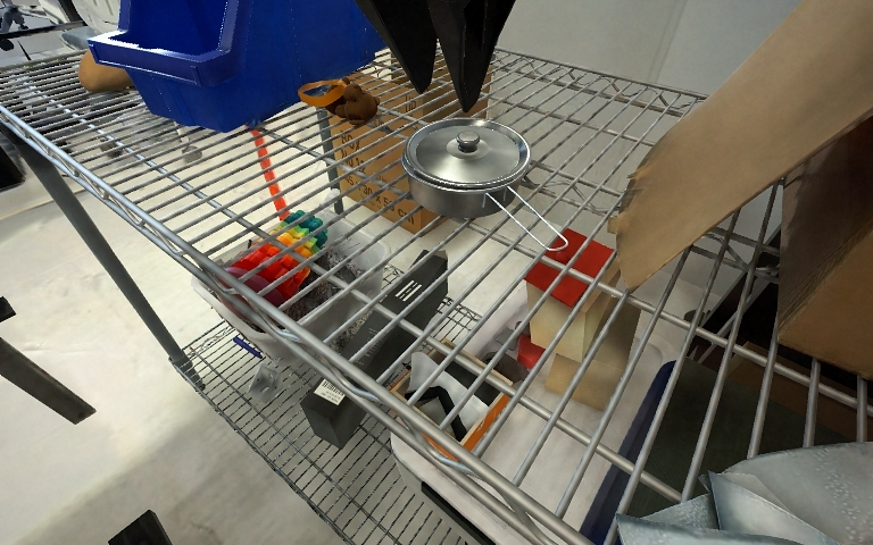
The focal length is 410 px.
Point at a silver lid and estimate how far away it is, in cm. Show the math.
Pixel: (426, 151)
Edge pixels: (403, 152), (531, 152)
Size in pixels = 531 − 403 = 128 px
Physical size ≈ 9.9 cm
Depth = focal length × physical size ÷ size in pixels = 410 × 9.9 ÷ 128 = 31.7 cm
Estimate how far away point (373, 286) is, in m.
0.980
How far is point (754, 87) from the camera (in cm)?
30.9
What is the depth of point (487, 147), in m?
0.322
